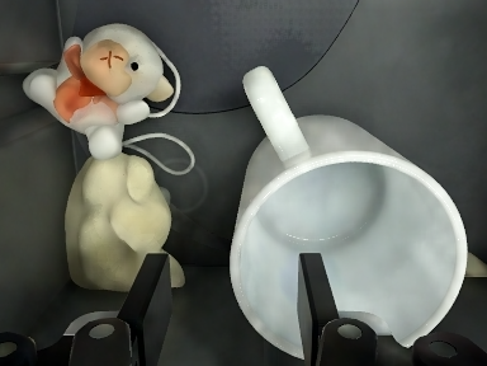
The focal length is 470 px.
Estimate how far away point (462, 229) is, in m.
0.150
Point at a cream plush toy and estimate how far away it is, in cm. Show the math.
Position in the image: (109, 228)
Opposite edges: (117, 156), (117, 291)
Apparent size = 291 - 156 = 135 px
True size ≈ 6.2 cm
Depth = focal length · true size / apparent size = 470 · 6.2 / 135 = 21.6 cm
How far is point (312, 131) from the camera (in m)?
0.183
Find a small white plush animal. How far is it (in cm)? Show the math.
Position in the image: (77, 88)
Opposite edges: (64, 124), (153, 43)
Apparent size = √((153 - 64)² + (124 - 43)²) = 120 px
True size ≈ 5.4 cm
Depth = focal length · true size / apparent size = 470 · 5.4 / 120 = 21.1 cm
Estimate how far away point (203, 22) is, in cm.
21.4
